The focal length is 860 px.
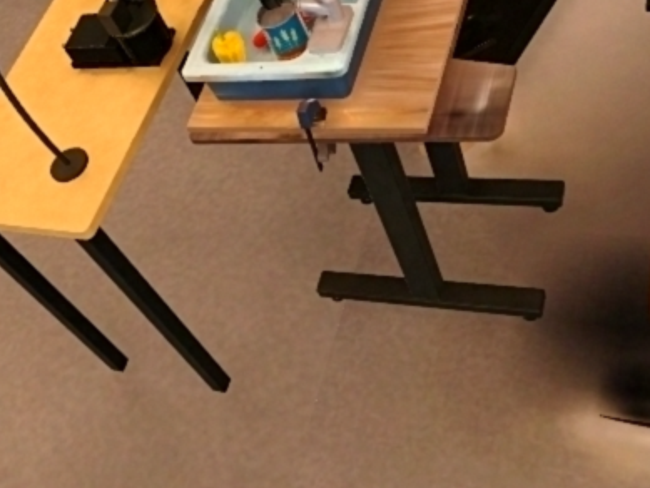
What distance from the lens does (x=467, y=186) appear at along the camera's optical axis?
1.945 m

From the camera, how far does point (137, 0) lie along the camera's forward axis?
1490mm

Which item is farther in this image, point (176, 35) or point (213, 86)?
point (176, 35)

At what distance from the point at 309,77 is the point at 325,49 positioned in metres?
0.044

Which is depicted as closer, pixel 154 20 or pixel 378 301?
pixel 154 20

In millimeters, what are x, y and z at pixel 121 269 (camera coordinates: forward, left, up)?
(1515, 362, -46)

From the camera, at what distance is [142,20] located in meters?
1.475

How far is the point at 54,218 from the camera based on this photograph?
4.577 ft

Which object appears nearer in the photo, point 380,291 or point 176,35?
point 176,35

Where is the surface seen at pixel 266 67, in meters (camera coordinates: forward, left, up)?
(1.270, 0.086, 0.258)

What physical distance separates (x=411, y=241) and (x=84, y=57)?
69.7cm

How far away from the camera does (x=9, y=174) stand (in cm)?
149.4

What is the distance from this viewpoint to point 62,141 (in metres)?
1.501

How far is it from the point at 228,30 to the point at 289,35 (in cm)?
15.7

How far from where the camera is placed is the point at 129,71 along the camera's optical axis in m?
1.554

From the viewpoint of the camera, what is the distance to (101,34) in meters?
1.548

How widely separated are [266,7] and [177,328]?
0.695 m
